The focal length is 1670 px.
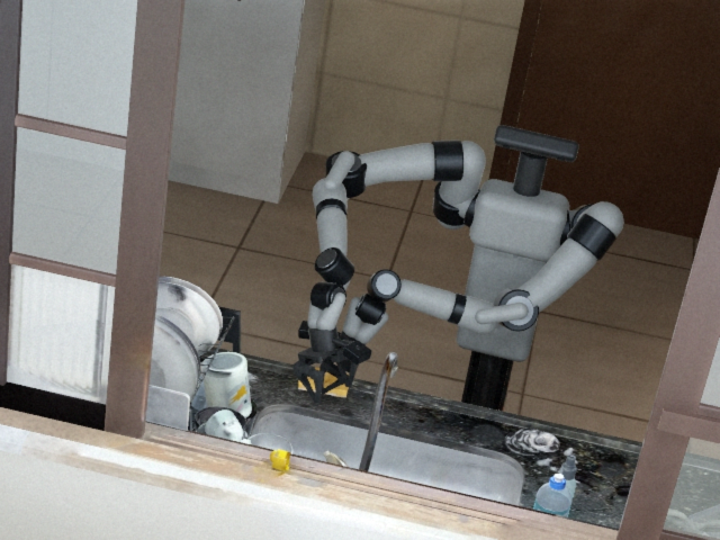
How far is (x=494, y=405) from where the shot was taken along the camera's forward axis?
157.67 inches

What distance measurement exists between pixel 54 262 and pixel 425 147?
981 mm

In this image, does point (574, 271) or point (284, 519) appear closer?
point (284, 519)

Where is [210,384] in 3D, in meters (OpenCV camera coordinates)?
(-0.293, 0.225, 3.295)

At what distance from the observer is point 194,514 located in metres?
2.983

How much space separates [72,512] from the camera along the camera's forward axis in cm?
303.3

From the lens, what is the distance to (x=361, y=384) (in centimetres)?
366.1

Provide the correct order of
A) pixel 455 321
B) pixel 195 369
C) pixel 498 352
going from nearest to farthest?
pixel 195 369, pixel 455 321, pixel 498 352

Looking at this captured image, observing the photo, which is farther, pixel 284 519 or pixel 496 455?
pixel 496 455

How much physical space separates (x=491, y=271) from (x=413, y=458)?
1.483 ft

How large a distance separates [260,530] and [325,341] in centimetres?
48.5

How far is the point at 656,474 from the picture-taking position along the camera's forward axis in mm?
2863

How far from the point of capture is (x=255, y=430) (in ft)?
11.665

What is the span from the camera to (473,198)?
143.68 inches

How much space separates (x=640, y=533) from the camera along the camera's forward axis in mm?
2928

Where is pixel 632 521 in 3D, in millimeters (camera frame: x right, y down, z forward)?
(475, 438, 2919)

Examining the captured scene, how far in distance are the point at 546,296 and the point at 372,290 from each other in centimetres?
36.4
